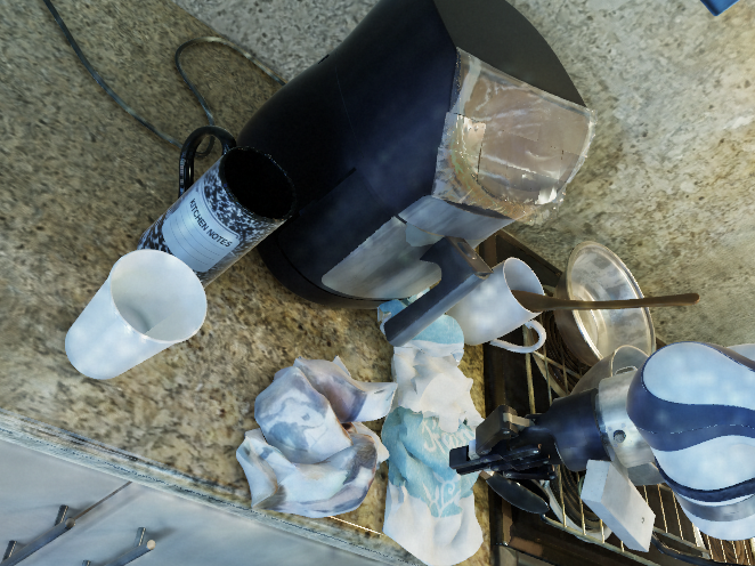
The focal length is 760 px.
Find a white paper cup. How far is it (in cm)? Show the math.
Location: (135, 308)
Edges: (65, 344), (196, 276)
Span in the image = √((196 − 65)² + (344 − 276)²) = 148 px
Actual span ≈ 12.6 cm
Depth = focal length × actual span / span in the image = 760 × 12.6 / 148 = 64.7 cm
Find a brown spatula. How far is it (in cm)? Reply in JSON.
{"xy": [541, 300], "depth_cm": 107.9}
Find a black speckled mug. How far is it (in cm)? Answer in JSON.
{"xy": [204, 217], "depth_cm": 71.7}
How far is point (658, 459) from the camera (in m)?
0.64
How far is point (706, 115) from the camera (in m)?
1.19
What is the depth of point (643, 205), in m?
1.33
